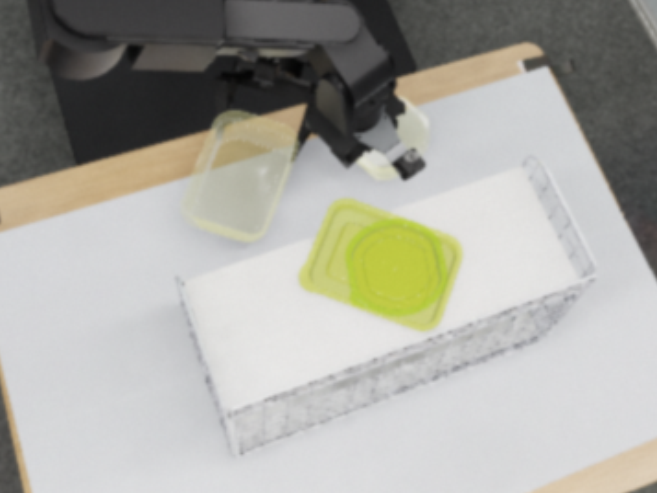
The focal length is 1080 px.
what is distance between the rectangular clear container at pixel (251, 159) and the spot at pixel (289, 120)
approximately 11 cm
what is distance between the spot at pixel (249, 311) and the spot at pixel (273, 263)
approximately 6 cm
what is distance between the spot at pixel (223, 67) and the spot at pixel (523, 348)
approximately 82 cm
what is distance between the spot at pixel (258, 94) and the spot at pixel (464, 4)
approximately 62 cm
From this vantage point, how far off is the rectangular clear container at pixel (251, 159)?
approximately 135 cm
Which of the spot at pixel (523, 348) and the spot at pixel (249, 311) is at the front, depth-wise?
the spot at pixel (249, 311)
